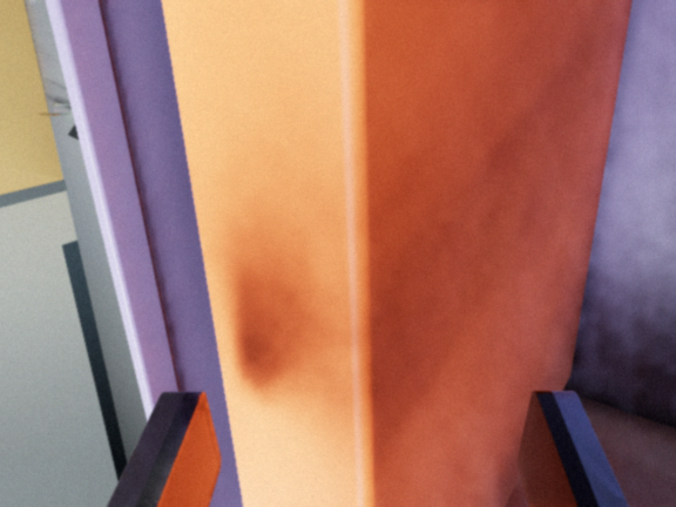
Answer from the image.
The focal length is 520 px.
The estimated depth of the surface at (166, 494) from the camera is 81 millimetres.
Seen from the camera, the surface at (614, 202) lies at a depth of 254 millimetres.
The image puts the surface at (278, 112) at a depth of 84 millimetres.
Weighing the surface at (121, 286) against the surface at (243, 54) for camera distance, the nearer is the surface at (243, 54).
